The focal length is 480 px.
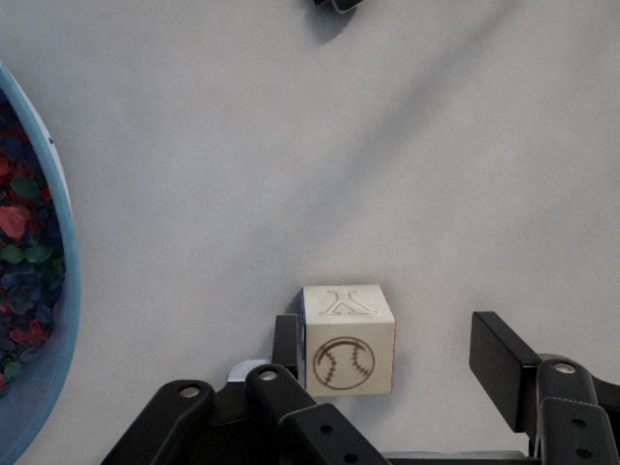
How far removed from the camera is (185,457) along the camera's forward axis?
110 millimetres

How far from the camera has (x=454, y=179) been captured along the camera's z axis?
0.588ft

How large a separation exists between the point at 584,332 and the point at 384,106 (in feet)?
0.420

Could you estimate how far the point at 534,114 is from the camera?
0.173 meters

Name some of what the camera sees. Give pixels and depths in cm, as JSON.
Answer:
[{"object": "letter block", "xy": [357, 315], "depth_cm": 16.5}]

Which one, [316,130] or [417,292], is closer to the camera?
[316,130]

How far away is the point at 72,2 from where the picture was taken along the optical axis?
0.155m

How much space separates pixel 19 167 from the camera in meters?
0.124

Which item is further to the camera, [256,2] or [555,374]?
[256,2]

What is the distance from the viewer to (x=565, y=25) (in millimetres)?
165

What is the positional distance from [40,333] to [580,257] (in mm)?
194

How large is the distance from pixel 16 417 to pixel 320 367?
0.091 meters

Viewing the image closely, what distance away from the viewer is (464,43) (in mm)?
165

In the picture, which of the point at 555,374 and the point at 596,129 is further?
the point at 596,129

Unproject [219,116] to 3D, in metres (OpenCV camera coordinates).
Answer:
(-0.031, -0.040, 0.168)

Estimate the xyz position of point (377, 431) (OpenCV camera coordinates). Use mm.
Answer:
(30, 87, 212)

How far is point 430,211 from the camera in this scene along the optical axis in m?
0.182

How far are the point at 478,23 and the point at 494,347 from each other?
0.349 feet
